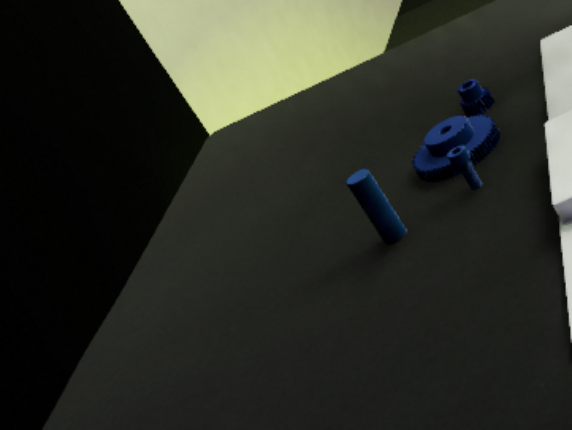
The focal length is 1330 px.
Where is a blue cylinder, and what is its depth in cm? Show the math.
Pixel: (381, 205)
Endpoints: (355, 173), (398, 241)
Size in pixels = sqrt((398 - 355)^2 + (241 - 173)^2) = 80 px
Physical size ≈ 5.1 cm
Depth = focal length * physical size / size in pixels = 1330 * 5.1 / 80 = 84.8 cm
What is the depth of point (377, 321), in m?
0.767
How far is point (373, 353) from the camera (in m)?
0.740
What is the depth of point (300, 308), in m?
0.834
